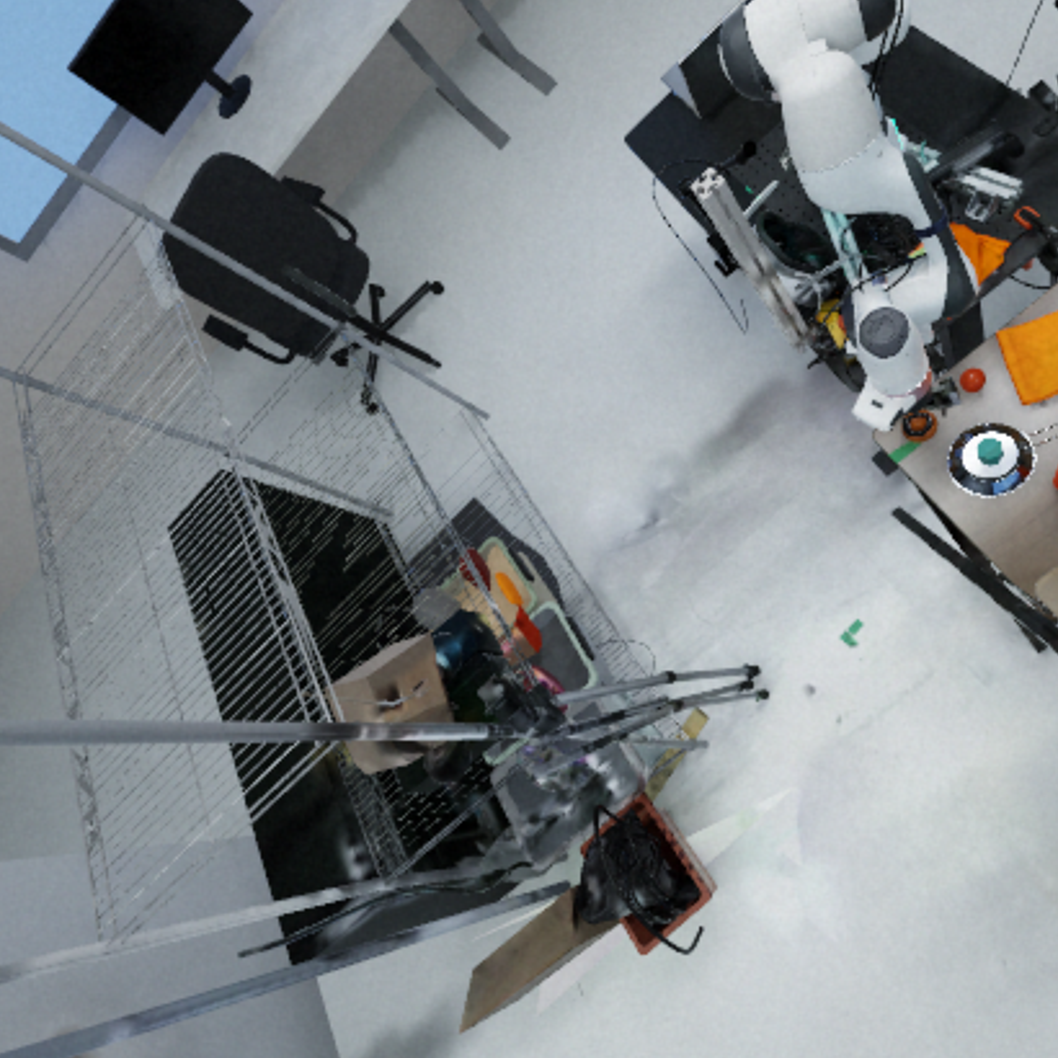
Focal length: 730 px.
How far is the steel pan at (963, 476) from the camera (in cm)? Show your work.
Real span ≈ 12.8 cm
Edges: (977, 495), (1004, 425)
Span in the image = √((1004 - 977)² + (495 - 425)²) = 75 px
Depth = focal length · real span / span in the image = 730 · 12.8 / 75 = 124.6 cm
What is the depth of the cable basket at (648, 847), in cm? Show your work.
Real span ≈ 35.7 cm
Edges: (580, 851), (712, 898)
Span in the image = √((712 - 580)² + (898 - 851)²) = 140 px
Depth = focal length · real span / span in the image = 730 · 35.7 / 140 = 186.2 cm
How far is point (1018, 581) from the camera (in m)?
1.20
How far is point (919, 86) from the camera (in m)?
1.52
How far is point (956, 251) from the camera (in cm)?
99.6
